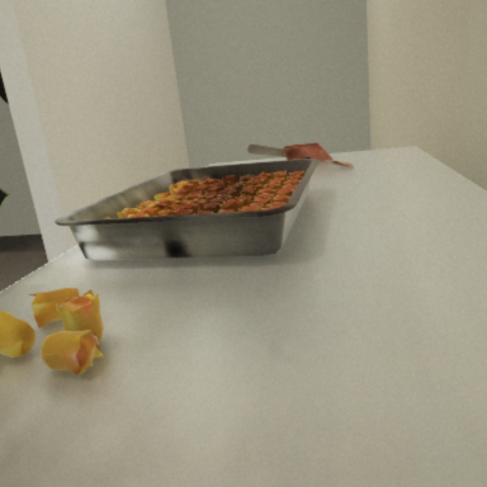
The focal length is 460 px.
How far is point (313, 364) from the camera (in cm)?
30.1
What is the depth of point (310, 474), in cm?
21.4
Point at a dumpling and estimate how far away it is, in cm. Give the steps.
Position in the image: (70, 344)
Opposite edges: (70, 331), (72, 372)
Size in the image = sqrt((72 - 70)^2 + (372 - 331)^2) = 41 px
Physical size: about 2.9 cm
Distance = focal length * physical size / size in the image = 460 * 2.9 / 41 = 32.5 cm
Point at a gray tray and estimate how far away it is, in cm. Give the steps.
Position in the image: (240, 227)
Opposite edges: (58, 224), (301, 205)
Size in the image = sqrt((301 - 58)^2 + (224 - 205)^2) = 244 px
Physical size: about 27.5 cm
Distance = focal length * physical size / size in the image = 460 * 27.5 / 244 = 51.8 cm
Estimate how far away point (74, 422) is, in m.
0.27
